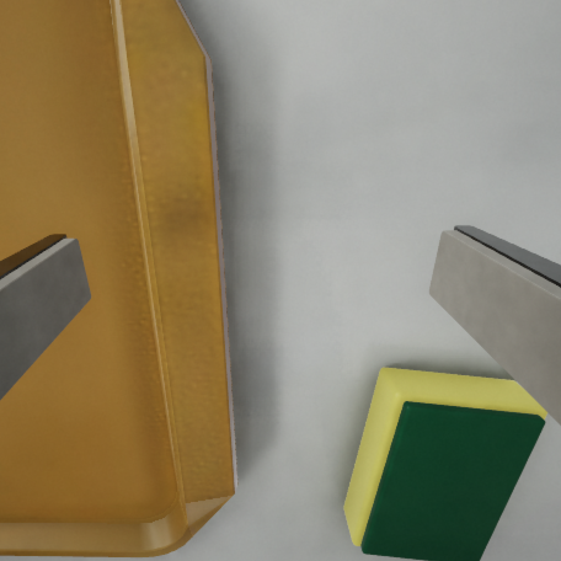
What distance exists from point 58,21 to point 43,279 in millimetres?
108

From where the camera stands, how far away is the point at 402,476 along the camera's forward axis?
6.51 inches

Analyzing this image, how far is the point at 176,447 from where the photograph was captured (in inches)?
5.54

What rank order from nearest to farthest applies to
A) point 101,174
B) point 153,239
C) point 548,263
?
point 548,263
point 153,239
point 101,174

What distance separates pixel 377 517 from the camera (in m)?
0.17

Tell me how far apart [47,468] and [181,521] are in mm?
81

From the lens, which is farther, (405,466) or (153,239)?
(405,466)

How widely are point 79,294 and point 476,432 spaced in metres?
0.16

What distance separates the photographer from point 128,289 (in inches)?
5.86

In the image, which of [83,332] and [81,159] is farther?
[83,332]

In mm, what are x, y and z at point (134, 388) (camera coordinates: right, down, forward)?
(-75, 54, 167)

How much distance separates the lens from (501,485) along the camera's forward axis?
0.559ft

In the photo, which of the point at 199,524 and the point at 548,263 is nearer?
the point at 548,263

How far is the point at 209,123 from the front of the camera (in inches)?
4.08

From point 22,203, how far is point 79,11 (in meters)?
0.08

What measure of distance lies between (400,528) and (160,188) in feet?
0.62

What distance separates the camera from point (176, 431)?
13.7cm

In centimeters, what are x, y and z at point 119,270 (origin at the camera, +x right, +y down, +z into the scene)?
(-7.3, -0.5, 14.5)

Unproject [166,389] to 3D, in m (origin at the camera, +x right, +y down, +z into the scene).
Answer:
(-0.046, 0.043, 0.131)

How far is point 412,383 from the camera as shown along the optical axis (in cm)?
16.6

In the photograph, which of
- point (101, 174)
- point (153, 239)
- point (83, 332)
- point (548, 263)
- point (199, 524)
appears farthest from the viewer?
point (199, 524)

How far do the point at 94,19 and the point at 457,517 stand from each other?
259 mm

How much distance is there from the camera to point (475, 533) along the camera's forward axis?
7.12 inches
